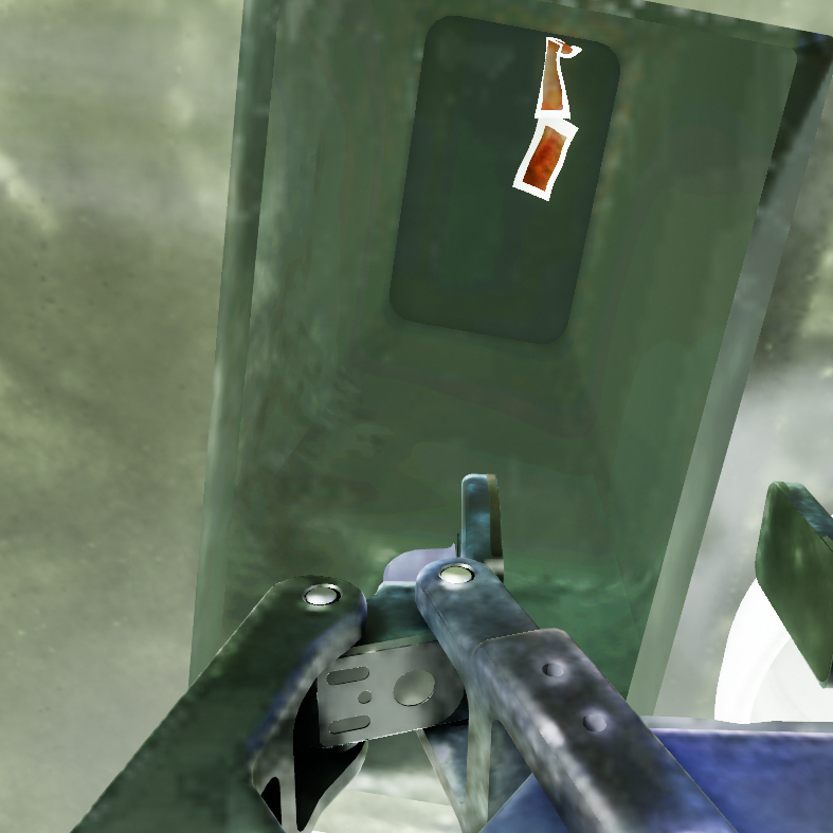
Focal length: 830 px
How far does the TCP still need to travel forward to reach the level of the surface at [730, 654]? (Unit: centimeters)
about 1.1 centimeters
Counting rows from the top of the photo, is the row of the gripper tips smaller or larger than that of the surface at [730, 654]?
smaller
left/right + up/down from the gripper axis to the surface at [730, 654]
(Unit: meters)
0.029 meters to the right and 0.042 meters down
